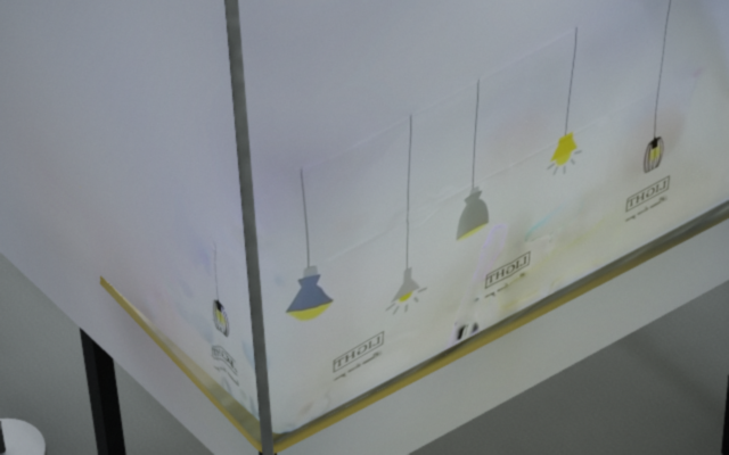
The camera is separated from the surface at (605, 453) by 512 cm.
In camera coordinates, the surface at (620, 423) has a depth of 518 cm.
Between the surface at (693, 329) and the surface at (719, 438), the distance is 31 cm.
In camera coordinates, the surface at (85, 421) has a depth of 523 cm.
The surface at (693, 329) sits 537 cm from the camera.
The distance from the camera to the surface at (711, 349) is 532 cm.
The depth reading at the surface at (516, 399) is 524 cm.
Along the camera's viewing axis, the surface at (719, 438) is 514 cm out.
